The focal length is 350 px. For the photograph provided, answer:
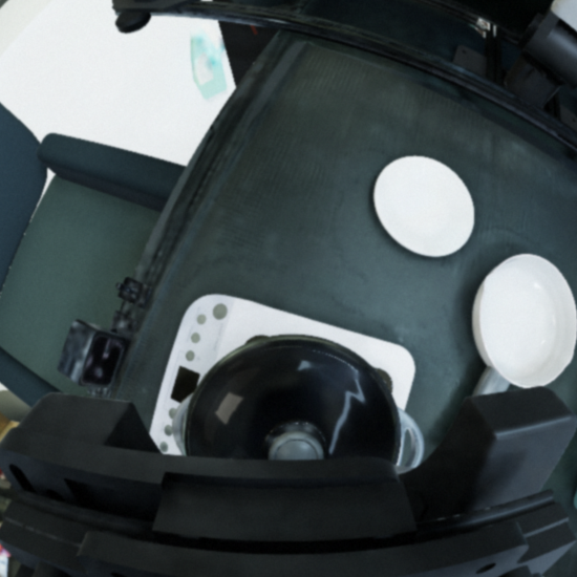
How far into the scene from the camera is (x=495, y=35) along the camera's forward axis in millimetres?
334

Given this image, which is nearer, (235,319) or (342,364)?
(342,364)

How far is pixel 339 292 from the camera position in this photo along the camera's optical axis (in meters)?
0.288

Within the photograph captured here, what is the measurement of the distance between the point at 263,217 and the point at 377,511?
284 millimetres

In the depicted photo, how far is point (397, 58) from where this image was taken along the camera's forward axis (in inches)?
13.10

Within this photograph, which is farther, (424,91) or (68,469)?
(424,91)

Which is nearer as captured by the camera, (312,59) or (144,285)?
(144,285)

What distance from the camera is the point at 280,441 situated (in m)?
0.151

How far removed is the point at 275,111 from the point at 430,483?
0.345 m

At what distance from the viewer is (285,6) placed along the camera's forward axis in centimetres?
35.7

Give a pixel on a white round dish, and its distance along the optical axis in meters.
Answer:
[403, 208], 0.298 meters

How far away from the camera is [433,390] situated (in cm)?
27.1

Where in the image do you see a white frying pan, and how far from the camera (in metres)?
[509, 300], 0.282 metres

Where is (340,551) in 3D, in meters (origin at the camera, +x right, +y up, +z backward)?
(0.006, -0.029, -0.030)

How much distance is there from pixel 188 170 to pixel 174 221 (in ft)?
0.177

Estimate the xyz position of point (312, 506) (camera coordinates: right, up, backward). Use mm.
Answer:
(3, -25, -34)

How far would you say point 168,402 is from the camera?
0.814 ft

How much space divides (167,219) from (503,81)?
0.435 metres

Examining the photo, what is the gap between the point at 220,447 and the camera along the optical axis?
16.5cm
